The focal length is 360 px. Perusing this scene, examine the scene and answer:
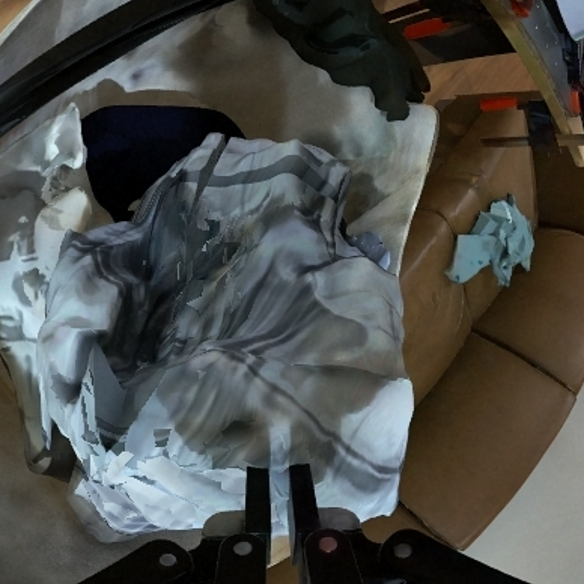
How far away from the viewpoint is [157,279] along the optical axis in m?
0.194

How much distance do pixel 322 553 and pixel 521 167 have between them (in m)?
1.234

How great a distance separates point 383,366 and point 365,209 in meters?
0.177

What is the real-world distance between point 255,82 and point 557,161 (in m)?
1.201

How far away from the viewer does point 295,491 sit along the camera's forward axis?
0.100m

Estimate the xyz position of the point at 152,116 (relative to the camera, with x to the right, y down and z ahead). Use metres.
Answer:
(-0.130, -0.161, 0.285)

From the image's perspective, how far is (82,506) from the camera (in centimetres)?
18.0

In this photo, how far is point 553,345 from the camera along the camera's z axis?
38.11 inches

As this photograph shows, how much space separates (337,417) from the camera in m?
0.127

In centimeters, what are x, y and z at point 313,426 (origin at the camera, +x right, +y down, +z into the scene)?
(0.8, 4.6, 11.5)

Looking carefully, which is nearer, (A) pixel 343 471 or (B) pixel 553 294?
(A) pixel 343 471

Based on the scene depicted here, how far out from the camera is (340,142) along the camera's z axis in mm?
317

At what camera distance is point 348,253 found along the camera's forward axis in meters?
0.200

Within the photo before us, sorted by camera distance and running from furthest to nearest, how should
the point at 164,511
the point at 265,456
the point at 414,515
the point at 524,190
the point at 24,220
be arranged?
the point at 524,190, the point at 414,515, the point at 24,220, the point at 164,511, the point at 265,456

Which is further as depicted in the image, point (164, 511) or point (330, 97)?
point (330, 97)

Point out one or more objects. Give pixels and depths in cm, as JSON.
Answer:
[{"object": "dark garment", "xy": [330, 33], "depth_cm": 23.3}, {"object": "teal shirt", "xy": [511, 232], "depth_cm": 85.2}]

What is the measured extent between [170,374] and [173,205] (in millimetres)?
96

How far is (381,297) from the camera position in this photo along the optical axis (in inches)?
5.53
